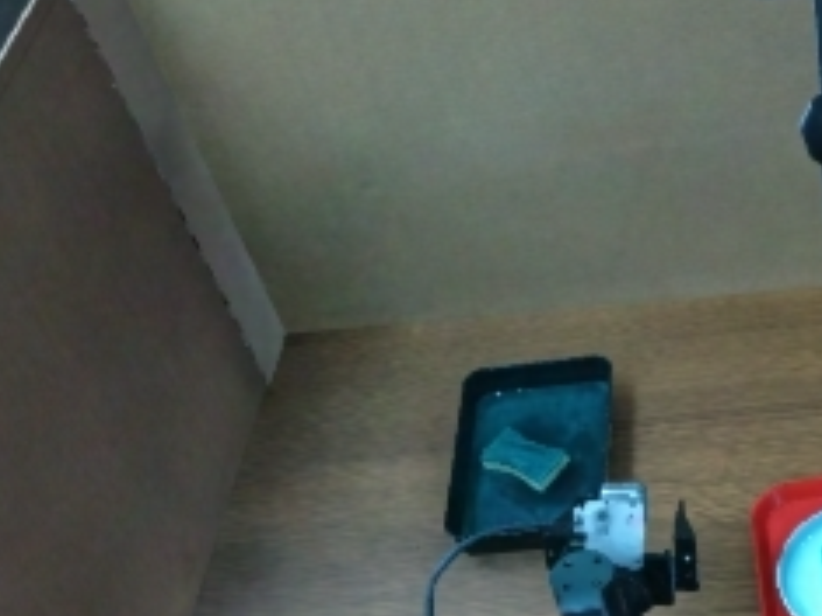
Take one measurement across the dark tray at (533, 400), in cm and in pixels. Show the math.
True size ≈ 18.1 cm
Edges: (455, 448), (608, 448)
Size in pixels = 608 - 455 = 153 px
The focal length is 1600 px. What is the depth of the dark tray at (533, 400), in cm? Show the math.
Distance from the camera = focal length · true size / size in pixels = 1600 · 18.1 / 153 = 189.3 cm
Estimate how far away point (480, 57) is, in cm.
178.2
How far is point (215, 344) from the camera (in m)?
1.958
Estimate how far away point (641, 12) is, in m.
1.713
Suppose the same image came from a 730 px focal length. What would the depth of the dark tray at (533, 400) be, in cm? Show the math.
Distance from the camera = focal length · true size / size in pixels = 730 · 18.1 / 153 = 86.4 cm
